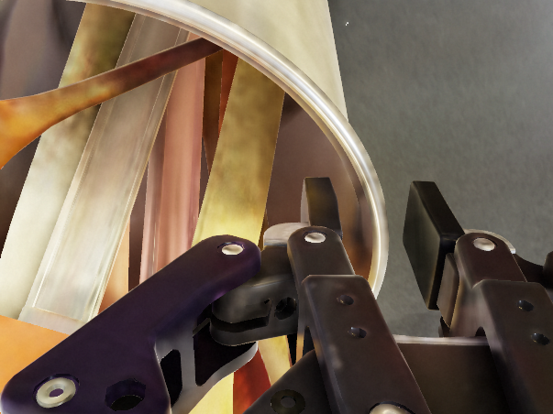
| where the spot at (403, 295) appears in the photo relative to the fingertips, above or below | below |
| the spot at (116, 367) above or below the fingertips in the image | below |
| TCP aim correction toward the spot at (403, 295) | right 5.8 centimetres; down 14.9 centimetres |
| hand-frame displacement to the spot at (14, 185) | left 12.8 centimetres; down 1.2 centimetres; forward 4.8 centimetres |
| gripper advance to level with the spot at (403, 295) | 16.9 centimetres |
